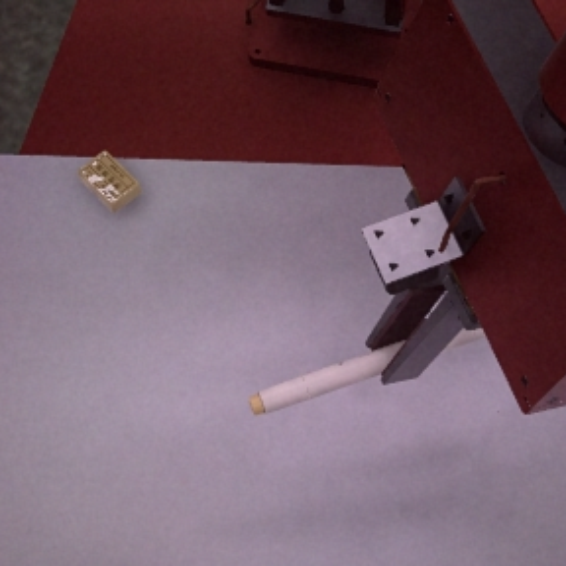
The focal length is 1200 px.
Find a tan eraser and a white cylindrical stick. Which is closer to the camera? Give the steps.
Tan eraser: at (122, 183), depth ≈ 71.6 cm
White cylindrical stick: at (376, 364), depth ≈ 58.9 cm
Depths: 58.9 < 71.6
Closer to the camera: white cylindrical stick
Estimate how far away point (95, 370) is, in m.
0.674
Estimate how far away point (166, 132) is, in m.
1.219
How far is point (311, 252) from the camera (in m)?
0.712
